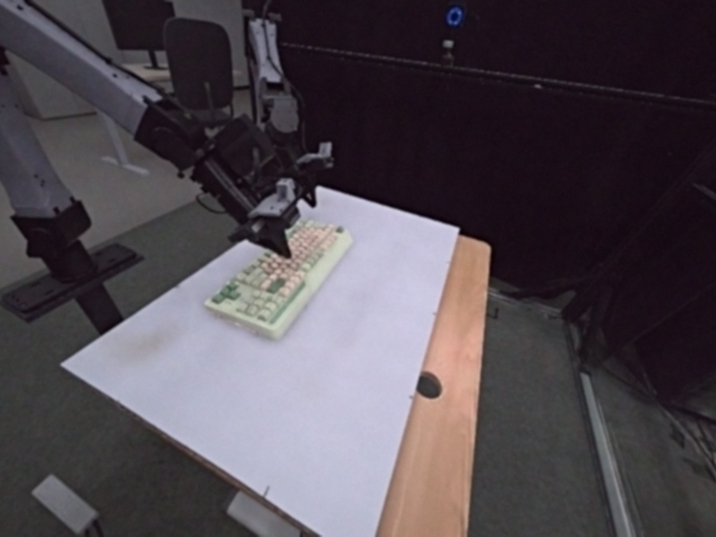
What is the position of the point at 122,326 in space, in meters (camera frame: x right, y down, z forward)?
(-0.407, 0.099, 0.471)

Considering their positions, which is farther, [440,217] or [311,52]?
[440,217]

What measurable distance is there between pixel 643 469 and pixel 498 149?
144.9cm

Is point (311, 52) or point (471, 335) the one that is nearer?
point (471, 335)

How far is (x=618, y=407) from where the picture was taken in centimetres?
127.5

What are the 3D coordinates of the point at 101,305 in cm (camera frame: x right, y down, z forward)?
(-54.2, 7.8, 57.3)

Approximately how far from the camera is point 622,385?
1369 mm

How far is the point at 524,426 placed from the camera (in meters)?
1.15

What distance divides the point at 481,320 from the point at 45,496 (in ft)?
4.18

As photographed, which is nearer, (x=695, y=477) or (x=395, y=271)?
(x=395, y=271)

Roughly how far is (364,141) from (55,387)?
6.027 ft

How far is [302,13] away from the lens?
58.89 inches

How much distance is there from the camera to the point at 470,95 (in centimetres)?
142.7

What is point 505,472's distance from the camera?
1013 mm

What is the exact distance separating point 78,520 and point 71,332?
779mm

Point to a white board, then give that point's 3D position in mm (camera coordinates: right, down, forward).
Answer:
(323,378), at (-56, 175, 450)

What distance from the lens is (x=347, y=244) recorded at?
0.73m

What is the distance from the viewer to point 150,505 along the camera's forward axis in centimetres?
80.5
